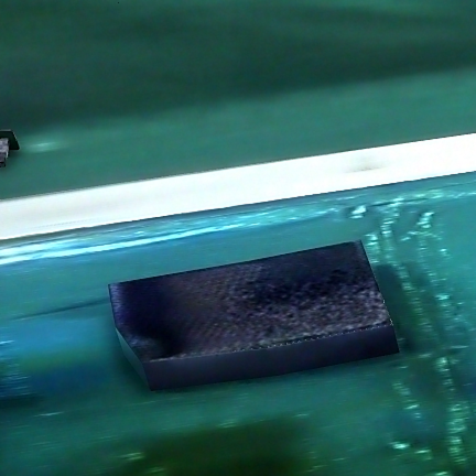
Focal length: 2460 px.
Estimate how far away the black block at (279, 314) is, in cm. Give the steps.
True size ≈ 15.8 cm
Opposite edges: (120, 342), (382, 296)
Apparent size = √((382 − 120)² + (342 − 296)²) = 266 px
Distance = focal length × true size ÷ apparent size = 2460 × 15.8 ÷ 266 = 146.1 cm
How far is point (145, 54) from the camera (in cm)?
181.0
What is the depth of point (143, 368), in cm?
143.3
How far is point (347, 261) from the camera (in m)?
1.507
